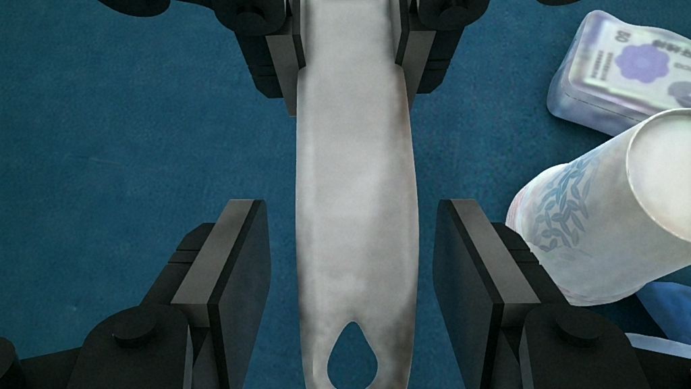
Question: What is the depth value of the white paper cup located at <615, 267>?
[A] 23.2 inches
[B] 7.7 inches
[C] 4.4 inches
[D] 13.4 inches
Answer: B

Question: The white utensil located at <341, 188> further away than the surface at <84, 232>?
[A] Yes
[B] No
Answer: B

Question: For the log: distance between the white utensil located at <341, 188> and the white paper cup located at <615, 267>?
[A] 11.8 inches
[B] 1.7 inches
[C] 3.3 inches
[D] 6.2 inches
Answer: D

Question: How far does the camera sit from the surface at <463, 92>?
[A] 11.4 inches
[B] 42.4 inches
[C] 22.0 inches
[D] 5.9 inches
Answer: A

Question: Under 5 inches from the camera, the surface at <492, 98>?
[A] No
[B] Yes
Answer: A

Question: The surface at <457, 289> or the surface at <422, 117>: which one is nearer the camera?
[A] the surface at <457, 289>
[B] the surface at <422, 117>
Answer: A

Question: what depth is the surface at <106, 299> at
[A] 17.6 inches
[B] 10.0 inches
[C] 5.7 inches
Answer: B

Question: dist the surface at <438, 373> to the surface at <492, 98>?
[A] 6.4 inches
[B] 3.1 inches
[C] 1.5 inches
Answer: A

